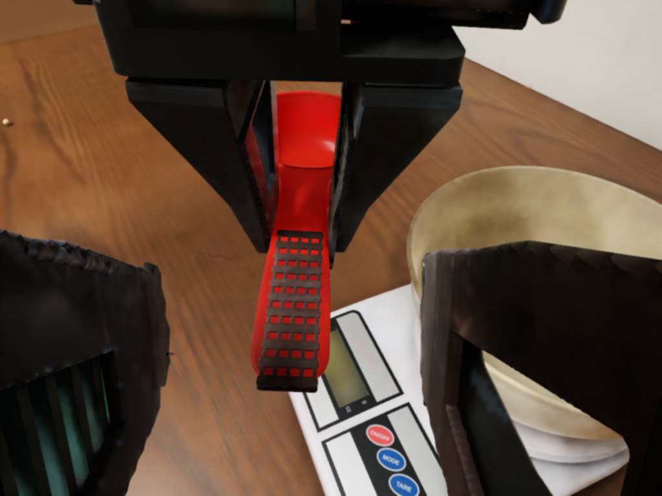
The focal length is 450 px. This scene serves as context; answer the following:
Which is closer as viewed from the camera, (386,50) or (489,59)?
(386,50)

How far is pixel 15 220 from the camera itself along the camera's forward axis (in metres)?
0.405

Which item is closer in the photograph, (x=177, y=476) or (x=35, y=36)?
(x=177, y=476)

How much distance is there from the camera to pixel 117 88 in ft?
1.913

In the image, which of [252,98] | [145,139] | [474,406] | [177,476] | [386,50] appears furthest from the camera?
[145,139]

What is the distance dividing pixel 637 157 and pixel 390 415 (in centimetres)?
41.4

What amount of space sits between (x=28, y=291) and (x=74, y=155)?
19.82 inches

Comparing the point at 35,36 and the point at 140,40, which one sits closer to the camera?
the point at 140,40

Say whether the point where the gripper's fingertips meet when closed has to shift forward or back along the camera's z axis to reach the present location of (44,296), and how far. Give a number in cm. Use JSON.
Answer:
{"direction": "back", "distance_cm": 4.1}

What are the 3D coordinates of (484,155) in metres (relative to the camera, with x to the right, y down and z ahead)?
(0.164, -0.099, 0.480)

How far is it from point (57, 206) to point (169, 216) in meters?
0.109

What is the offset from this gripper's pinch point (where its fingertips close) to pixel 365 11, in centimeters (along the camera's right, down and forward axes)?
(1.5, -6.7, 1.2)

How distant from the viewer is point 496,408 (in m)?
0.068

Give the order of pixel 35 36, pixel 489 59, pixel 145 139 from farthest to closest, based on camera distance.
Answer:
pixel 35 36, pixel 489 59, pixel 145 139

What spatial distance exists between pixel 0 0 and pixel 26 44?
2.48 inches

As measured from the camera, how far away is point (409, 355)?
28.5 centimetres

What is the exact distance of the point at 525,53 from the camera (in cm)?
57.5

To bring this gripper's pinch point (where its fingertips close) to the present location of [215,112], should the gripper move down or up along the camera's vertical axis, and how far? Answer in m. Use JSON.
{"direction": "up", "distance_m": 0.042}

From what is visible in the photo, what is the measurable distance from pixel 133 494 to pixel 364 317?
0.558 ft

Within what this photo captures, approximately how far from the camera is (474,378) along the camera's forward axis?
0.072 metres

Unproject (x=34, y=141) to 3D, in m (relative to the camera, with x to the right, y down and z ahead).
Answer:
(-0.328, -0.118, 0.495)

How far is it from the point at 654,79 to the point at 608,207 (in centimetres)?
29.0

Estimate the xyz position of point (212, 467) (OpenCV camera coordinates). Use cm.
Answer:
(-6.9, 12.7, 25.9)

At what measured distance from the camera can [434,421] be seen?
0.228 ft

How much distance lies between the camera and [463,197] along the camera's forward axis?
0.286 metres

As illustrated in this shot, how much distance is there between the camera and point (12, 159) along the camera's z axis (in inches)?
18.53

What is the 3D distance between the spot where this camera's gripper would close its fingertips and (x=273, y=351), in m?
0.034
